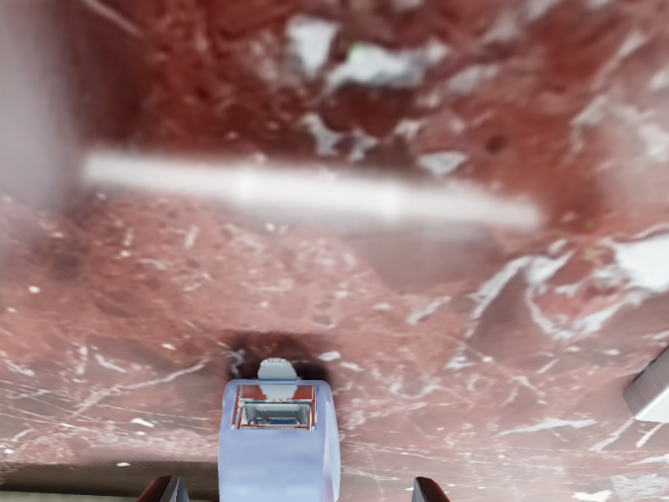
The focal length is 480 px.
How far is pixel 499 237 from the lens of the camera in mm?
81

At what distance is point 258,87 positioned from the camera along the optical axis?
0.063 m

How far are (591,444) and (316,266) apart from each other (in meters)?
0.094

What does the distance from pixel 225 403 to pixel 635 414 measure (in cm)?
8.7

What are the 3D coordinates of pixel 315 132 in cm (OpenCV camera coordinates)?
(-0.3, -1.7, 6.8)

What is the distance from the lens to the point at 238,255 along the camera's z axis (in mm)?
83

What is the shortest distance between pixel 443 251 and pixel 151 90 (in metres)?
0.052

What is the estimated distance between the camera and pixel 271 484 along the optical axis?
0.292ft

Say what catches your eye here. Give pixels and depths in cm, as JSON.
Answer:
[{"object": "blue small stapler", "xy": [274, 423], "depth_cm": 10.0}]

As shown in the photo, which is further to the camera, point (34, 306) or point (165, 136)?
point (34, 306)

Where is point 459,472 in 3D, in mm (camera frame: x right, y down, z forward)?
(35, 63, 138)

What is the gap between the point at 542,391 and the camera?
4.39 inches

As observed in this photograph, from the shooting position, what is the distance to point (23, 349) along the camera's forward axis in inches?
3.90

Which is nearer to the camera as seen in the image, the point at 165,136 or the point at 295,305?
the point at 165,136

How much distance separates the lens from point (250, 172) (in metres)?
0.072

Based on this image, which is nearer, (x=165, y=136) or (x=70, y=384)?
(x=165, y=136)

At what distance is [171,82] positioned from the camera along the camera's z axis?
2.46 inches

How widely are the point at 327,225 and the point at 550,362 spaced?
0.060 m
